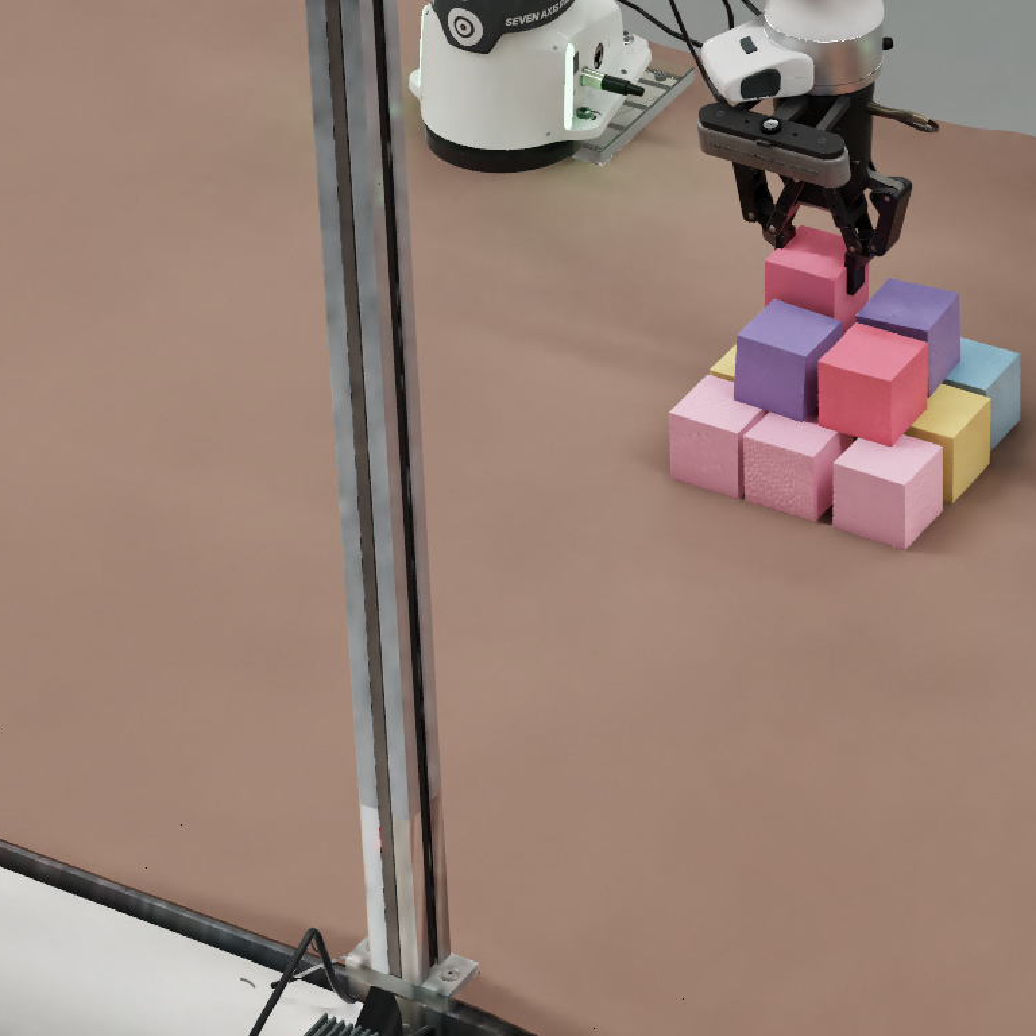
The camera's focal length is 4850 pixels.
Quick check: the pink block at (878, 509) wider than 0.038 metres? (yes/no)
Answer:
Yes
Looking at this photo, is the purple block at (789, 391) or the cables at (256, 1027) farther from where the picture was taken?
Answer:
The purple block
